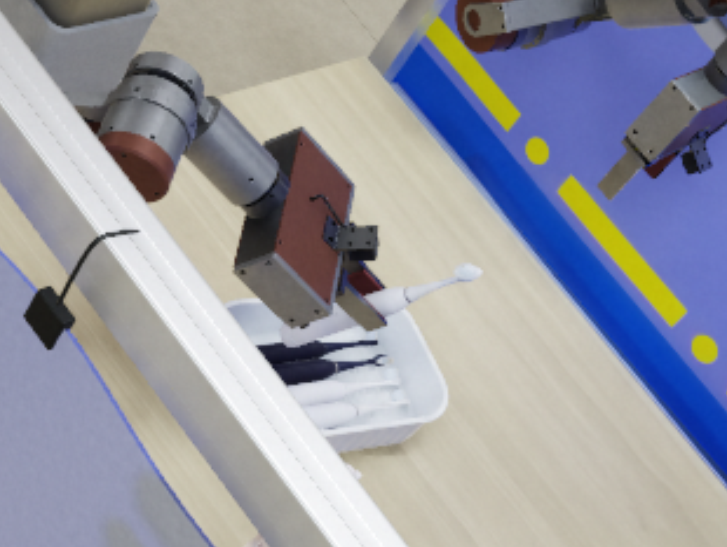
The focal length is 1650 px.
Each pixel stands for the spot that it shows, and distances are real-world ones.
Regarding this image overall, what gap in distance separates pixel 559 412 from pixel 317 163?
20.97 inches

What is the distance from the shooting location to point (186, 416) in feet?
1.998

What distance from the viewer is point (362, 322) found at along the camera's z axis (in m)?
1.472

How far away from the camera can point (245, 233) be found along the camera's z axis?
4.518 feet

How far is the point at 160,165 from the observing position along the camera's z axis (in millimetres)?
1239

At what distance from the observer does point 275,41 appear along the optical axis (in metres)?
3.255

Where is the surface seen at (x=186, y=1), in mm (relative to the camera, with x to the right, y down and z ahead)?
(-341, -524, 3198)

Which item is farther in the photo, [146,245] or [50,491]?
[50,491]

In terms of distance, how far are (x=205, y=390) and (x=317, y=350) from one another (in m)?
1.067

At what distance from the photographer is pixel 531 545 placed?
1678 millimetres

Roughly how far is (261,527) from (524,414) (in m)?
1.218

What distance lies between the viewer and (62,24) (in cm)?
162.5

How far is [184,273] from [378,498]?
1.025 meters

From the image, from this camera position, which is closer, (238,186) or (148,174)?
(148,174)

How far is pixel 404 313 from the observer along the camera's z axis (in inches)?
67.06

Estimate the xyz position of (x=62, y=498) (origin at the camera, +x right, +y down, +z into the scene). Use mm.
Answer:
(-121, 90, 660)

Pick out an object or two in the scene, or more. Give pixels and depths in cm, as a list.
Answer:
- black electric toothbrush (329, 369): 165.7 cm
- white electric toothbrush (381, 299): 146.7 cm

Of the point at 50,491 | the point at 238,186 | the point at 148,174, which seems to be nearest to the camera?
the point at 50,491
